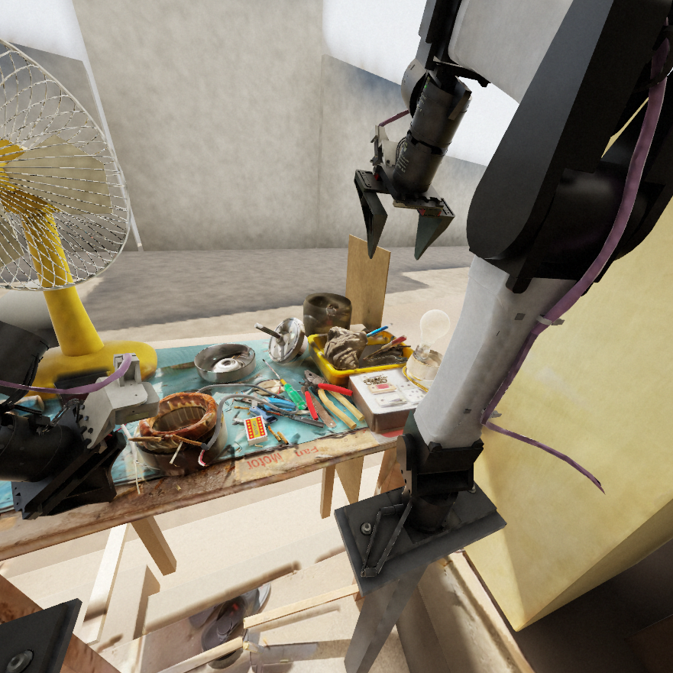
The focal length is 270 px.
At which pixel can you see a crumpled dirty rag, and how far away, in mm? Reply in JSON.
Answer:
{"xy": [351, 348], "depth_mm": 624}

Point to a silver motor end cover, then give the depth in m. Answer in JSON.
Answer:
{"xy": [217, 357], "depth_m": 0.687}

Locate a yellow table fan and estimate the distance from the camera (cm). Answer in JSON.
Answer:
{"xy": [70, 176], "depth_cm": 46.2}

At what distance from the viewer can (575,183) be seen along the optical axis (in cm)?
15.1

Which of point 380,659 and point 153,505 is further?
point 380,659

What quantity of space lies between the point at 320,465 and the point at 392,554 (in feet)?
0.578

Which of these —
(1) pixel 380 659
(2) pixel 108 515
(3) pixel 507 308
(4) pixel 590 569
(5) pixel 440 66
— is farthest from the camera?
(1) pixel 380 659

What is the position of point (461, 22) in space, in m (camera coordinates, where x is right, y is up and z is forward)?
(0.111, 0.270, 0.255)

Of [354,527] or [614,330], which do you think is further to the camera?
[614,330]

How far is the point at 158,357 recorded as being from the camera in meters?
0.676

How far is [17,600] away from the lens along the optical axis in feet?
1.300

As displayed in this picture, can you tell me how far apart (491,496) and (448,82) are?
0.818 metres

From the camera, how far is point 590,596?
2.190 feet

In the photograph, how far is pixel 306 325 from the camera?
78.3cm

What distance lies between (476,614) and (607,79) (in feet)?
3.359

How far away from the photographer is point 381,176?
1.372 feet

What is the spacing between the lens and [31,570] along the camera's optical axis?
4.061 feet

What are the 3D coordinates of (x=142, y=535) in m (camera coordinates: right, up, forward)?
(-0.696, -0.733, 0.942)

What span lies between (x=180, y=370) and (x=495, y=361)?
65.1cm

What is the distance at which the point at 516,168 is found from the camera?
16.3 cm
